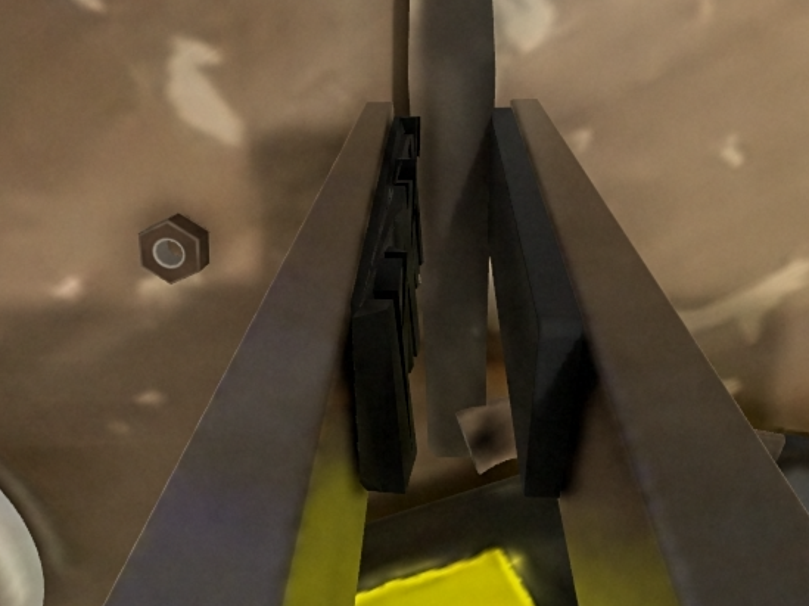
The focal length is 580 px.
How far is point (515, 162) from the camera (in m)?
0.06
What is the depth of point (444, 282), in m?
0.09
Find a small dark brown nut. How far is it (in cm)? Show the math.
Location: (198, 246)
Edge pixels: (140, 266), (208, 232)
Size in pixels = sqrt((208 - 140)**2 + (266 - 232)**2) = 76 px
Actual size ~ 1.4 cm
Depth = focal length * actual size / size in pixels = 580 * 1.4 / 76 = 10.7 cm
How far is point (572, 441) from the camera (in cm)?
4.3
